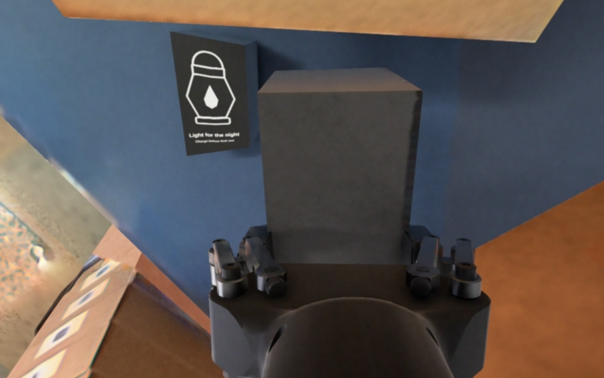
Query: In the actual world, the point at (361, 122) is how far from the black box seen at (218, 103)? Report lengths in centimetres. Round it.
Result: 26 cm
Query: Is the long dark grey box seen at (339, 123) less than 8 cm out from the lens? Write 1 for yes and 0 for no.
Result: 0
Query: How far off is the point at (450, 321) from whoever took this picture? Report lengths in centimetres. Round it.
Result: 11 cm
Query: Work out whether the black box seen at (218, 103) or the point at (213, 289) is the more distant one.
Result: The black box seen at (218, 103)
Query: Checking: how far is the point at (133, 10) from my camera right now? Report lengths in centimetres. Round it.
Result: 20 cm
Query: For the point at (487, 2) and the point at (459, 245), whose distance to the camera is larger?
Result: The point at (487, 2)
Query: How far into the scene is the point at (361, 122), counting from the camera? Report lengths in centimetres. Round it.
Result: 16 cm
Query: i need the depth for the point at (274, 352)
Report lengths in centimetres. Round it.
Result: 9 cm
